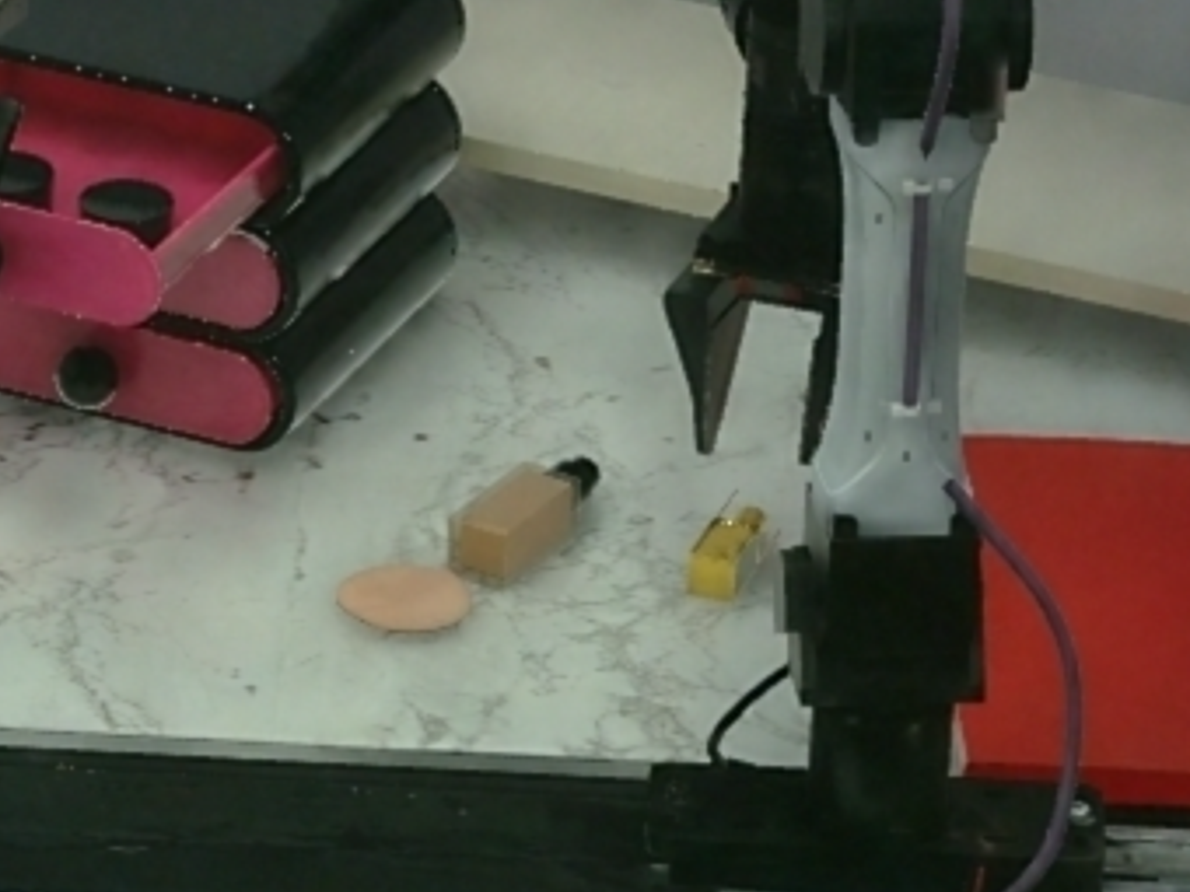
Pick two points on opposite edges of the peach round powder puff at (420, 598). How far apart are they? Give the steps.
True span ≈ 6.3 cm
Edge pixels: (336, 598), (472, 598)
Span in pixels = 472 − 336 = 136 px
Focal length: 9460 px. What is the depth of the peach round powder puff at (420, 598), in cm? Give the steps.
Depth = focal length × true span / span in pixels = 9460 × 6.3 / 136 = 438.2 cm
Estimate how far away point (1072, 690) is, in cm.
410.5
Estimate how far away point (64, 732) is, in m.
4.28
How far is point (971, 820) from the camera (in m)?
4.16
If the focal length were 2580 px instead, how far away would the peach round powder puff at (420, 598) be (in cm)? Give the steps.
Depth = focal length × true span / span in pixels = 2580 × 6.3 / 136 = 119.5 cm
